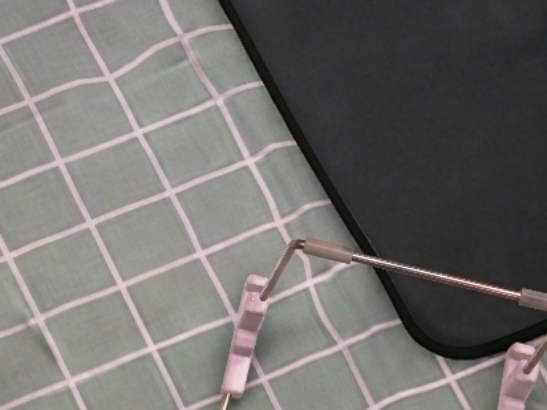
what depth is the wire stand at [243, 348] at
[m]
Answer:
1.78
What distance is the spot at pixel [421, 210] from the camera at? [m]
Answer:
1.84
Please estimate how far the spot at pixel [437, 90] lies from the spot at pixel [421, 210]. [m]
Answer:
0.07
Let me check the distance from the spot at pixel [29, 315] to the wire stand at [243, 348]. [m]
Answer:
0.11
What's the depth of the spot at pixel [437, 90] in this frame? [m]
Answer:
1.87
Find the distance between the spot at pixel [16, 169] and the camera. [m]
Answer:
1.82
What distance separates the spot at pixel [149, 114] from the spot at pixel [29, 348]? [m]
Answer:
0.15
